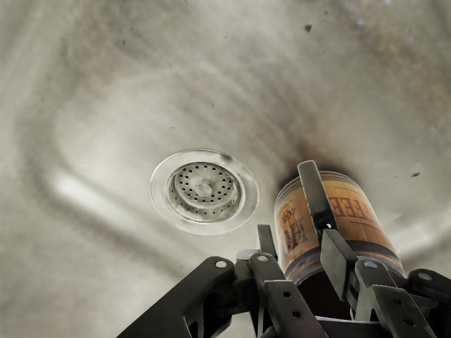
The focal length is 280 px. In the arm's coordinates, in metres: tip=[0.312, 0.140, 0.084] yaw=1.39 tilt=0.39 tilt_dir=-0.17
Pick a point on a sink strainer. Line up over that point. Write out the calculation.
Sink strainer: at (198, 182)
Going straight down, the gripper lands at: (276, 148)
Gap right in the picture ≈ -0.081 m
Gap up in the picture ≈ -0.065 m
Picture right, in the arm's axes = (cos(yaw), sin(yaw)) = (cos(1.39), sin(1.39)) = (0.180, 0.984)
Picture up, in the arm's axes = (-sin(yaw), cos(yaw)) = (-0.984, 0.180)
Move = gap right × picture right + gap up × picture up = -0.081 × (0.180, 0.984) + (-0.065) × (-0.984, 0.180) = (0.049, -0.091) m
Target = tip + move = (0.312, 0.140) + (0.049, -0.091) = (0.361, 0.049) m
Distance to move = √(0.049² + (-0.091)²) = 0.103 m
Lined up before the move (within 0.02 m)? 0.103 ≥ 0.02, so no
